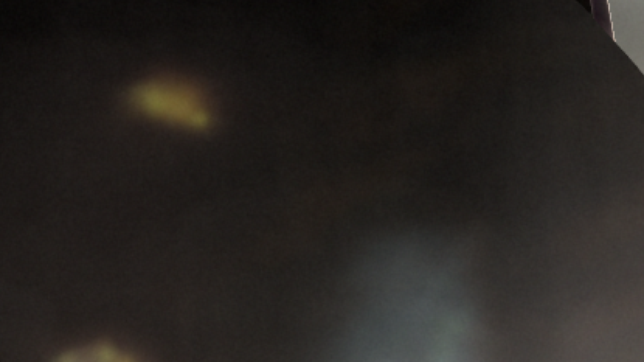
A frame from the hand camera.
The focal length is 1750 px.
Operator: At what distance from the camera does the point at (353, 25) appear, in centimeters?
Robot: 14.6 cm
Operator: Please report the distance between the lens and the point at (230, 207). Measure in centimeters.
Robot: 13.9 cm
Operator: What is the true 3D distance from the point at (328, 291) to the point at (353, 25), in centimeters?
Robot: 2.5 cm
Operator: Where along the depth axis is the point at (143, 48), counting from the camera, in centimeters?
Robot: 14.7 cm
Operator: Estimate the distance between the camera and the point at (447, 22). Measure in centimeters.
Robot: 14.6 cm
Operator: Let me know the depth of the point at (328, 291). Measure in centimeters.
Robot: 13.4 cm
